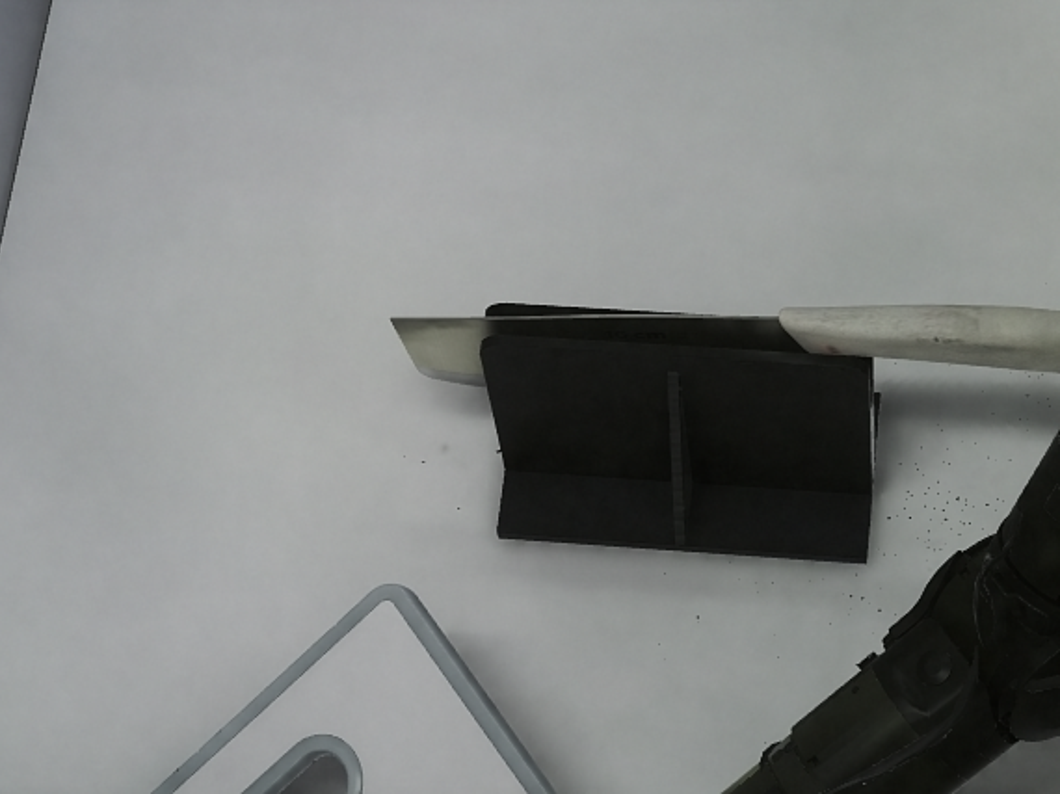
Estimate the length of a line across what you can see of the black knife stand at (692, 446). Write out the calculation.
Actual size ≈ 15.9 cm
Edges: (496, 433), (875, 460)
Size in pixels = √((875 - 496)² + (460 - 433)²) = 380 px
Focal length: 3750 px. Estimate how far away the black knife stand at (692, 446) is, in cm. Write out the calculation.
Depth = focal length · actual size / size in pixels = 3750 · 15.9 / 380 = 156.9 cm
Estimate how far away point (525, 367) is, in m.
1.53
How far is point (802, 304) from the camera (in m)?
1.64
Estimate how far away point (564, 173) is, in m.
1.69
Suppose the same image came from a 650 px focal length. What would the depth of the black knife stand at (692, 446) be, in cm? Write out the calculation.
Depth = focal length · actual size / size in pixels = 650 · 15.9 / 380 = 27.2 cm
